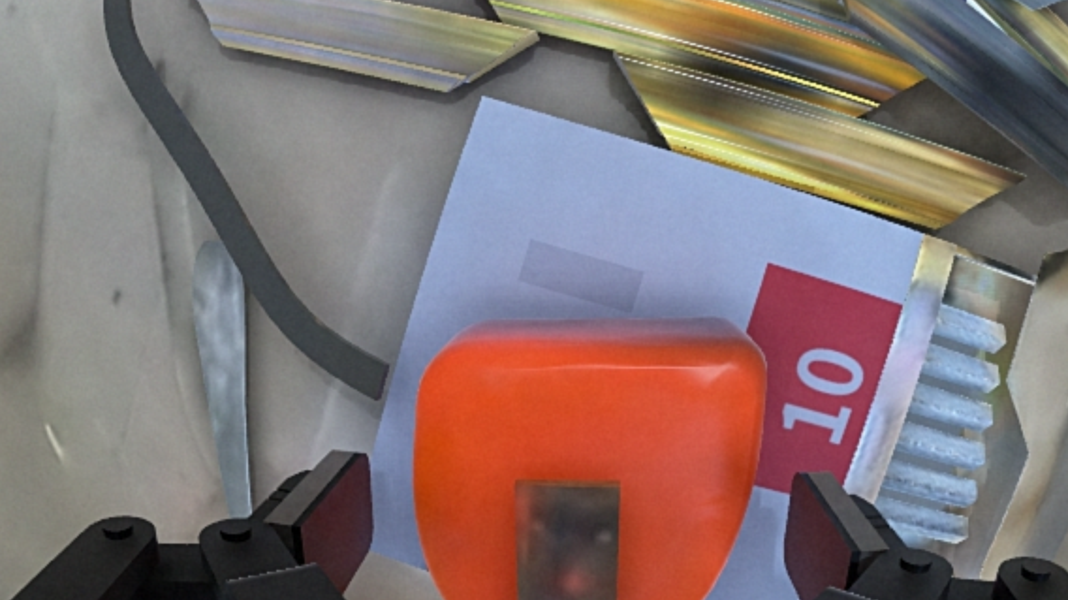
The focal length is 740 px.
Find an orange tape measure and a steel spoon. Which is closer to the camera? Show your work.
Orange tape measure: at (542, 525), depth ≈ 13.3 cm
Steel spoon: at (228, 382), depth ≈ 19.8 cm
Compare the depths: 13.3 < 19.8
Closer to the camera: orange tape measure
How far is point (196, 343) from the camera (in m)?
0.201
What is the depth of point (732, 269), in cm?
17.0
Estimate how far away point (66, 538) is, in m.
0.208
